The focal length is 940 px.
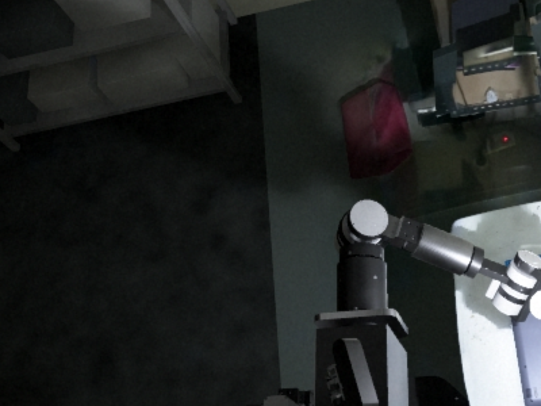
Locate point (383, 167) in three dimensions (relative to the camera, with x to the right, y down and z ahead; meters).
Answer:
(0.423, -0.134, 3.509)

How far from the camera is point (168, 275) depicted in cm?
366.4

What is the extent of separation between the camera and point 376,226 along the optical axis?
2.223m

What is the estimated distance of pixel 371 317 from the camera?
83.10 inches

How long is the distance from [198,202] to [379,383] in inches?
73.07

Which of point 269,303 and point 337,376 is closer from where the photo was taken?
point 337,376

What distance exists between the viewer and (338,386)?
189.9 cm

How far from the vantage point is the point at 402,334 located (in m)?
2.231

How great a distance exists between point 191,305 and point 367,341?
1605 mm

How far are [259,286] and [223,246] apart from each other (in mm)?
225

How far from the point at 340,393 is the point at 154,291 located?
1851 millimetres

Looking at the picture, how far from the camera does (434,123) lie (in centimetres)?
350.5

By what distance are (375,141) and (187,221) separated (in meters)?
0.806

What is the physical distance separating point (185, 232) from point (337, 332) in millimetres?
1703

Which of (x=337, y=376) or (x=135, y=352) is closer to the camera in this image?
(x=337, y=376)

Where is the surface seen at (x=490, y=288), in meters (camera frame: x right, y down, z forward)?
(0.533, 0.209, 2.259)

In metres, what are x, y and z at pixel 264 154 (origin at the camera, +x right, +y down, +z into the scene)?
(-0.023, -0.191, 3.751)

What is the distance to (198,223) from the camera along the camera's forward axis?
12.190 ft

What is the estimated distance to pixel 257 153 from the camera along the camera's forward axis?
3.763 metres

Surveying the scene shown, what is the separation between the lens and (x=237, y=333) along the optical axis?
11.411 ft

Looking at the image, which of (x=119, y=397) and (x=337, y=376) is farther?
(x=119, y=397)
